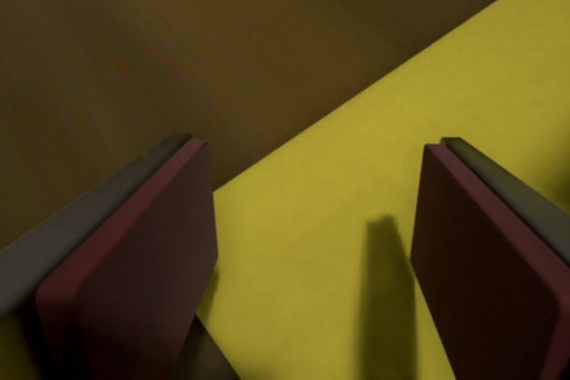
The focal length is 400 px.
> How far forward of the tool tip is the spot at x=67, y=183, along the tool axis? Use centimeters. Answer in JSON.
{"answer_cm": 3.4}
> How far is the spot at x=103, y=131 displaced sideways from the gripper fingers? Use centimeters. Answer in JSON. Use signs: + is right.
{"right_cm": -6.1}
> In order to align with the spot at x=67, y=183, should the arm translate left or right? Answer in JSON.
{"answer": "left"}
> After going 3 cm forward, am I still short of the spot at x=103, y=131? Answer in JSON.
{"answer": true}
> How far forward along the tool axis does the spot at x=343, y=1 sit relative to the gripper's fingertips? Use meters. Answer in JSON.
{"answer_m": 0.094}
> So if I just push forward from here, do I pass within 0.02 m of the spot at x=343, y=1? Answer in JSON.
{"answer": false}
